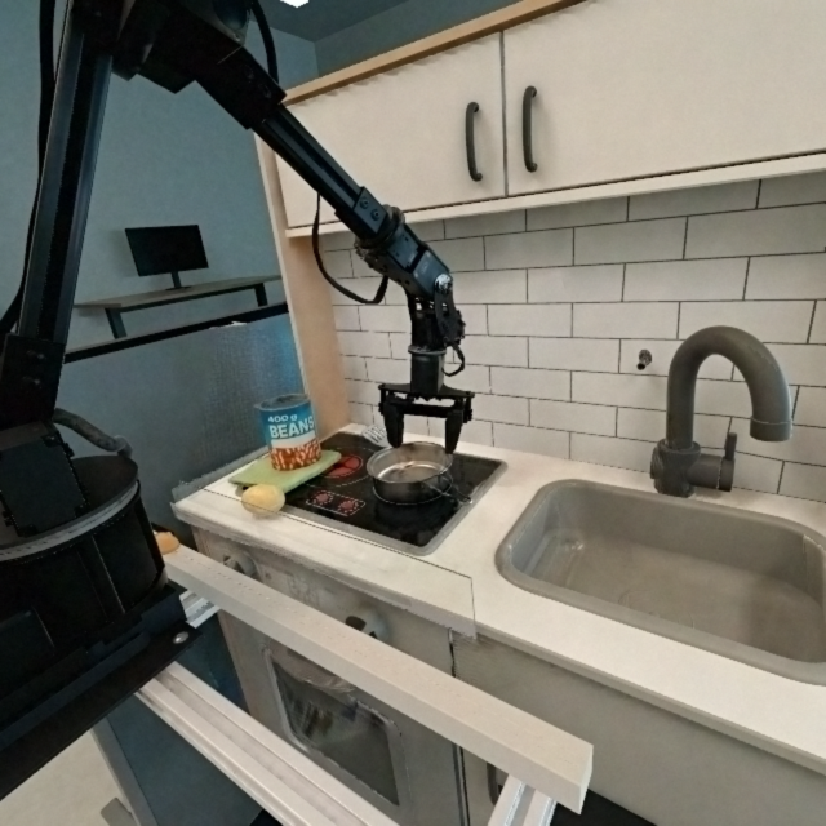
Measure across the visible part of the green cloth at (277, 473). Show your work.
Actual size ≈ 11.7 cm
Edges: (232, 476), (323, 470)
Apparent size = √((323 − 232)² + (476 − 470)²) = 91 px
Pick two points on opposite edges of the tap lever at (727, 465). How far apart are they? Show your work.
Actual size ≈ 5.7 cm
Edges: (724, 491), (732, 432)
Apparent size = √((732 − 724)² + (491 − 432)²) = 60 px
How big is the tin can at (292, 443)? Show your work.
Actual size ≈ 7.6 cm
Edges: (285, 409), (298, 468)
Apparent size = √((298 − 285)² + (468 − 409)²) = 60 px
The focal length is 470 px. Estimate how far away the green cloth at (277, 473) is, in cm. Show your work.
Depth = focal length × actual size ÷ apparent size = 470 × 11.7 ÷ 91 = 60.4 cm
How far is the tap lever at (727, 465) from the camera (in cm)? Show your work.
Depth = focal length × actual size ÷ apparent size = 470 × 5.7 ÷ 60 = 44.6 cm
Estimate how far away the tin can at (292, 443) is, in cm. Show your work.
Depth = focal length × actual size ÷ apparent size = 470 × 7.6 ÷ 60 = 59.5 cm
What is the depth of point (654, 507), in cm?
46.4
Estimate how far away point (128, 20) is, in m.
0.231
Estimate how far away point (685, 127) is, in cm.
34.6
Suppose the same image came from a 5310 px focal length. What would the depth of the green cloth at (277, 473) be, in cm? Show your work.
Depth = focal length × actual size ÷ apparent size = 5310 × 11.7 ÷ 91 = 682.7 cm
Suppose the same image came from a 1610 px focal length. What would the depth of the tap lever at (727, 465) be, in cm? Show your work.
Depth = focal length × actual size ÷ apparent size = 1610 × 5.7 ÷ 60 = 152.9 cm
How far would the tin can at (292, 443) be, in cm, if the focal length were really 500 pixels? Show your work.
Depth = focal length × actual size ÷ apparent size = 500 × 7.6 ÷ 60 = 63.3 cm
